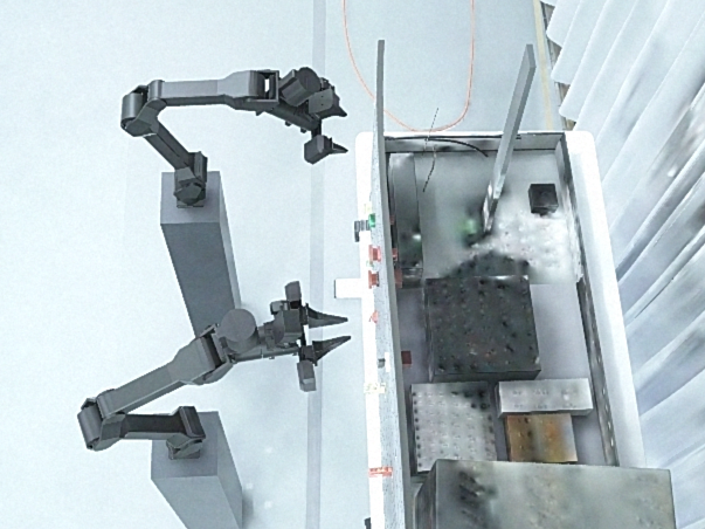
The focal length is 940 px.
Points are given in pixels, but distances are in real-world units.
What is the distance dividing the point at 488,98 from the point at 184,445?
2001 millimetres

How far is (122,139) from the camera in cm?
327.9

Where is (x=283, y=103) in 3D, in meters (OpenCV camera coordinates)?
(-0.139, -0.323, 1.883)

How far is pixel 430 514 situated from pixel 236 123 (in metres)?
1.976

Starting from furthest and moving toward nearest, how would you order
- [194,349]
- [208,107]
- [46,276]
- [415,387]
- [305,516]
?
1. [208,107]
2. [46,276]
3. [305,516]
4. [415,387]
5. [194,349]

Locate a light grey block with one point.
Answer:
[559, 399]

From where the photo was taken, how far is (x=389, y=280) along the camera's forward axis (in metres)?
1.523

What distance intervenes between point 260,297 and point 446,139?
1.048 meters

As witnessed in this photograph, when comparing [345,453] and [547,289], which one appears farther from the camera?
[345,453]

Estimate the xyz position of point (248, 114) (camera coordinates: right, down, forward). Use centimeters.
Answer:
(-37.2, -53.7, 334.7)

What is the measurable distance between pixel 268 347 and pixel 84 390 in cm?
150.4

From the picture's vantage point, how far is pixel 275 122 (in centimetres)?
333.8

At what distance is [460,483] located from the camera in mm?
1638

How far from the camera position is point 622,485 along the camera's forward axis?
5.410ft

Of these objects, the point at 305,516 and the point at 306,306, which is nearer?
the point at 306,306

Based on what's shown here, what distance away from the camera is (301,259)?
312.0 cm

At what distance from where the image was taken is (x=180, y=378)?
1.583m

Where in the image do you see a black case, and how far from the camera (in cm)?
(463,336), 203.7 cm

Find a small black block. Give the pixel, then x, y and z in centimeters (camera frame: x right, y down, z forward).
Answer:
[537, 196], at (44.3, -16.4, 224.3)

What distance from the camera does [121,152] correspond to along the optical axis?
325.8 cm
